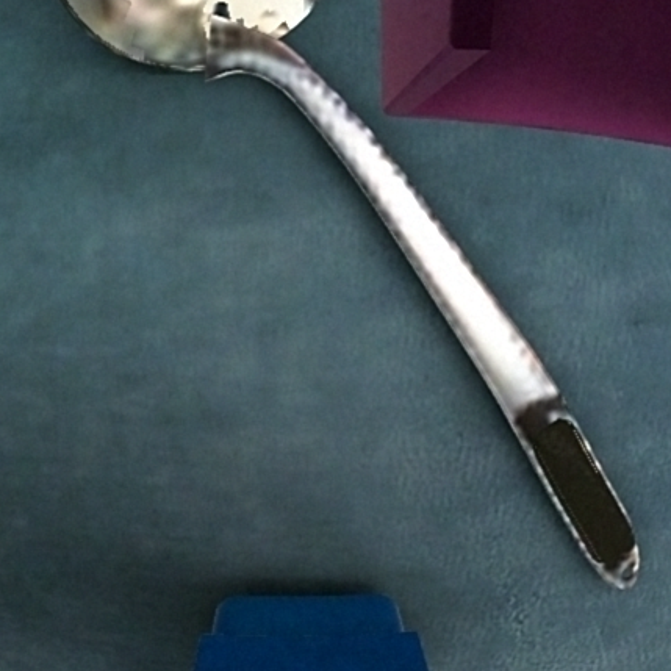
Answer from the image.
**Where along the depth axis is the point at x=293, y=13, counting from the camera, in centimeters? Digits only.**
14.3

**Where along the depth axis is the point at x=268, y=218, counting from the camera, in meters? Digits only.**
0.155

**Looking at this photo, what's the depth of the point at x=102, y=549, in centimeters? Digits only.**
17.3

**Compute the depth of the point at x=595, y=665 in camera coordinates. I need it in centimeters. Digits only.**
20.0

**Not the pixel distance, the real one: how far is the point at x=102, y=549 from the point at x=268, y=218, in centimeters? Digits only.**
12.0

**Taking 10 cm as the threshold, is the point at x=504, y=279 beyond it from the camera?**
yes

